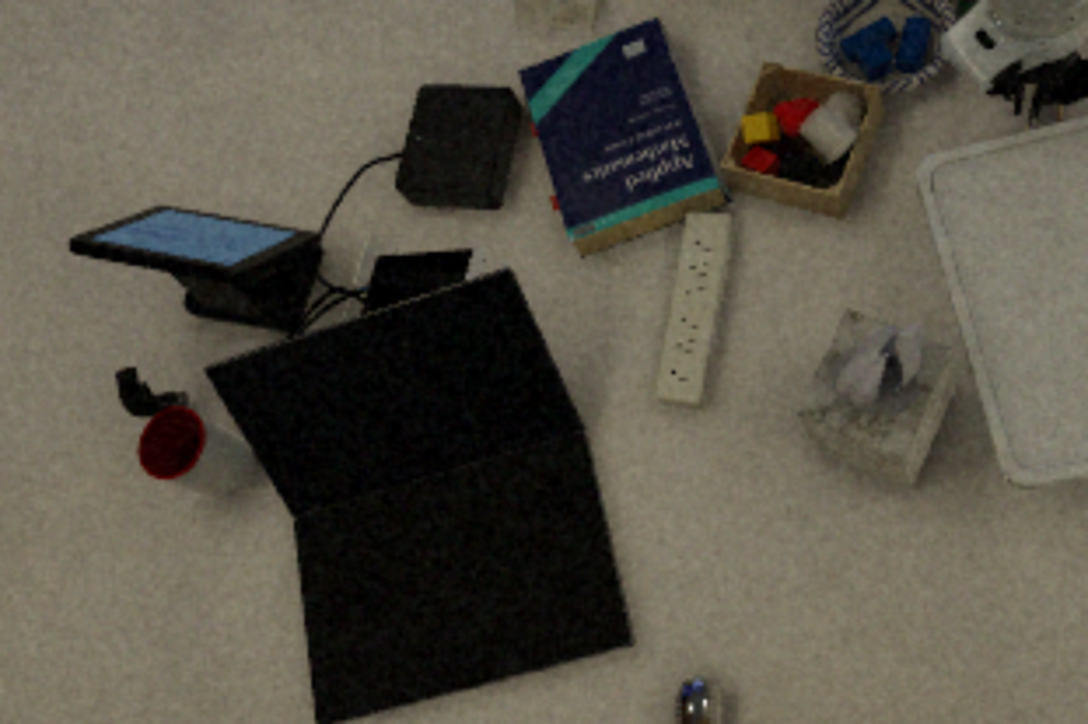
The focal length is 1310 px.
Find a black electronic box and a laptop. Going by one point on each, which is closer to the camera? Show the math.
Black electronic box: pixel (470, 120), depth: about 152.5 cm
Laptop: pixel (488, 498), depth: about 136.8 cm
Comparison: 136.8 < 152.5
Answer: laptop
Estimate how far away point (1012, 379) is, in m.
1.16
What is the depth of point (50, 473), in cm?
156.7
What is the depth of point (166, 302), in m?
1.62
